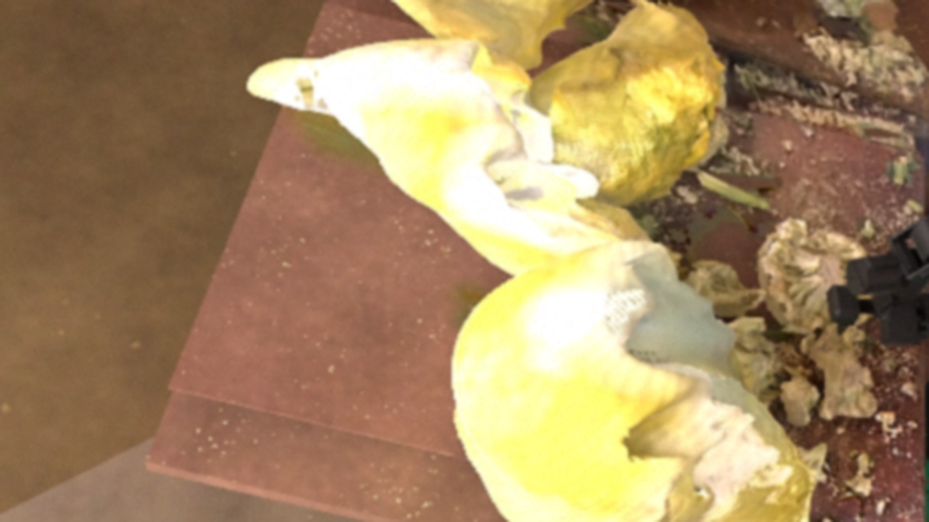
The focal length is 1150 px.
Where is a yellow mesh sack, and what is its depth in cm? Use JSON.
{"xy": [616, 448], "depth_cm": 152.5}
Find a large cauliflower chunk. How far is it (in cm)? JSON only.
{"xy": [839, 356], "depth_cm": 192.8}
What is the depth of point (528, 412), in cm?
155.9
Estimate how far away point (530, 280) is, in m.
1.642
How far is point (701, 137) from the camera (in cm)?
202.9
